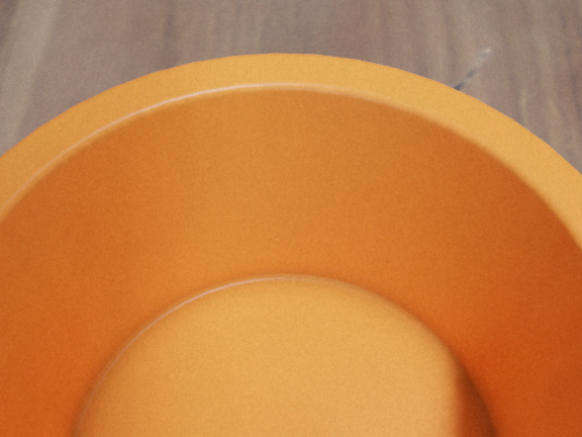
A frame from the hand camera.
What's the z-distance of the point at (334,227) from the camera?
Approx. 3.7 inches
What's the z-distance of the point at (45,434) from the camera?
Approx. 3.3 inches
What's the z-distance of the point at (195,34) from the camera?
Approx. 9.5 inches
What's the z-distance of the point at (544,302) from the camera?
Approx. 3.0 inches
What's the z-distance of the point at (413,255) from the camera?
Approx. 3.6 inches
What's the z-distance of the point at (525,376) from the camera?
Approx. 3.2 inches
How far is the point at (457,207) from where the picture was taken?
Approx. 3.2 inches
